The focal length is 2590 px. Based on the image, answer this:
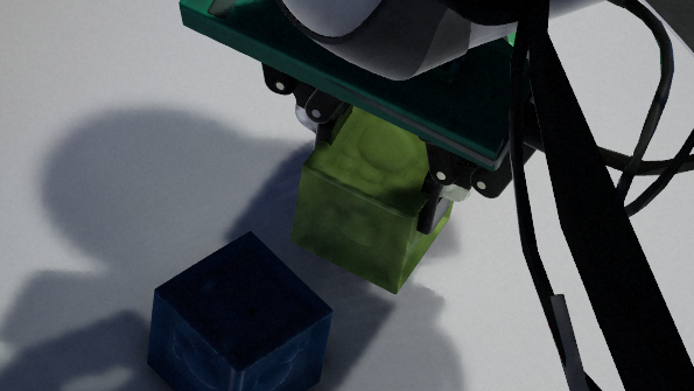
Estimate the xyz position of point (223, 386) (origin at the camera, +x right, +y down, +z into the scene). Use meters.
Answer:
(-0.052, 0.081, 1.094)

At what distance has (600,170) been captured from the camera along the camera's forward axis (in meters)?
0.788

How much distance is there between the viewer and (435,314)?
1.169 m

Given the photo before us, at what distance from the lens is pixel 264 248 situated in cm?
111.2

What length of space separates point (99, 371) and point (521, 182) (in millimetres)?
383

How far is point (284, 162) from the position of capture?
3.987ft

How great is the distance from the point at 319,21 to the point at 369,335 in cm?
35.3

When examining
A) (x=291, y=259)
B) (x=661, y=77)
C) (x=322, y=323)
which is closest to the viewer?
(x=661, y=77)

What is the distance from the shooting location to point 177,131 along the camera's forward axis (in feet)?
4.000

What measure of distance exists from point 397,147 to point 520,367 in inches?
4.75

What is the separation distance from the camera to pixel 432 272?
1.185 metres

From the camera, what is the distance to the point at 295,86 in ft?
3.593

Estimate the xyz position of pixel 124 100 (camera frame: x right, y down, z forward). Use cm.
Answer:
(-10.6, -4.5, 122.7)

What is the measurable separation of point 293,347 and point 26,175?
172 mm

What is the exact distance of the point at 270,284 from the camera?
1.104 meters

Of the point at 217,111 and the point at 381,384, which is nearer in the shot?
the point at 381,384

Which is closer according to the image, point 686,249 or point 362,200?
point 362,200
